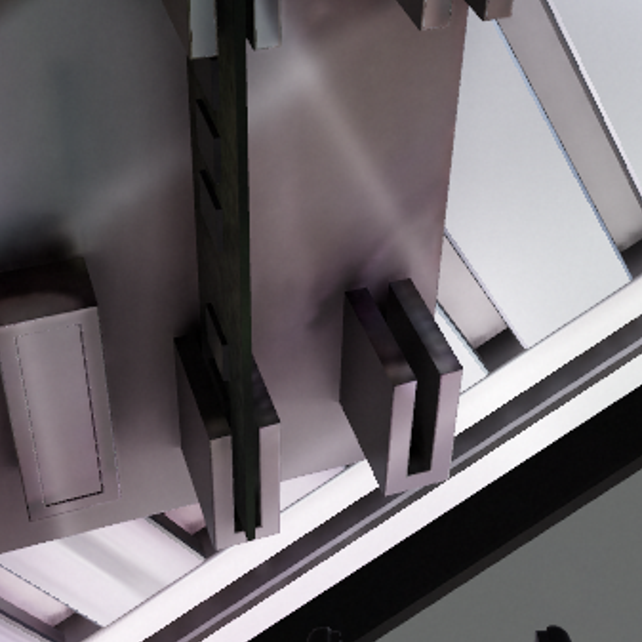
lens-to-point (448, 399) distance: 241 mm
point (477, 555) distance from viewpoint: 1661 mm
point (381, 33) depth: 213 mm
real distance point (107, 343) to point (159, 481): 44 mm
